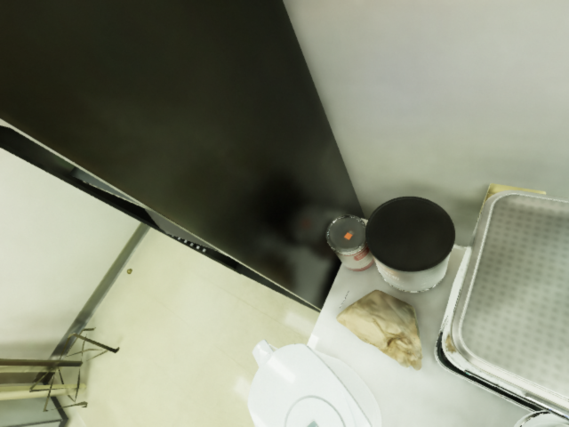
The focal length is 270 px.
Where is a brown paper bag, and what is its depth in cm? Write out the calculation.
Position in the image: (398, 342)
Edge pixels: (375, 346), (404, 301)
Size in pixels = sqrt((404 - 375)^2 + (346 - 301)^2) = 54 px
True size ≈ 11.3 cm
Distance = focal length * true size / size in pixels = 270 * 11.3 / 54 = 56.5 cm
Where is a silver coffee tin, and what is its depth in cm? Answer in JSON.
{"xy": [364, 255], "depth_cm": 62.4}
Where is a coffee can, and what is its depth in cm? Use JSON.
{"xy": [421, 284], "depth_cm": 56.9}
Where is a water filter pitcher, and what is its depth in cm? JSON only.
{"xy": [352, 392], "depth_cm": 39.4}
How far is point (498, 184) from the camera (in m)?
0.47
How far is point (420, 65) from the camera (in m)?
0.36
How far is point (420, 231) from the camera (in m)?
0.52
